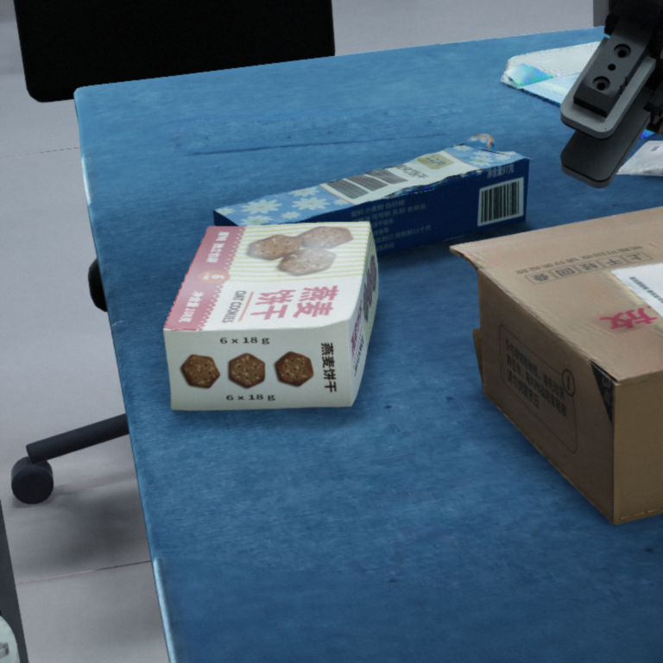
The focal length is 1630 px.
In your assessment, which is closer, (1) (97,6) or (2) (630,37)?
(2) (630,37)

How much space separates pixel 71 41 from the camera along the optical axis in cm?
203.4

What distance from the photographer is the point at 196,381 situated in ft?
2.82

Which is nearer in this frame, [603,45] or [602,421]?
[603,45]

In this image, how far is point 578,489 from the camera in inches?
29.93

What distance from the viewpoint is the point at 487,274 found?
32.44 inches

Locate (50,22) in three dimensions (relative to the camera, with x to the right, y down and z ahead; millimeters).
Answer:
(-347, -382, 2019)

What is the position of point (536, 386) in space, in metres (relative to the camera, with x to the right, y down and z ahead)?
(0.099, 0.026, 0.787)

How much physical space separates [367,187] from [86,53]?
1080 millimetres

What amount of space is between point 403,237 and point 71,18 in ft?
3.58

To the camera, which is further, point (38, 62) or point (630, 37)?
point (38, 62)

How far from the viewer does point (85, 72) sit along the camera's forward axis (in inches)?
80.79

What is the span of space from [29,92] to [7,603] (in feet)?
3.04

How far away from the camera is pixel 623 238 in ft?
2.80

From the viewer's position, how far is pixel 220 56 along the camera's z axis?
2078 millimetres

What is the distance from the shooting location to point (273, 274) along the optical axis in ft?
3.02

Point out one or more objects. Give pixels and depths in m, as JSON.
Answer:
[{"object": "cookie box", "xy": [252, 319], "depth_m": 0.859}]

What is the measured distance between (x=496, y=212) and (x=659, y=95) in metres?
0.42
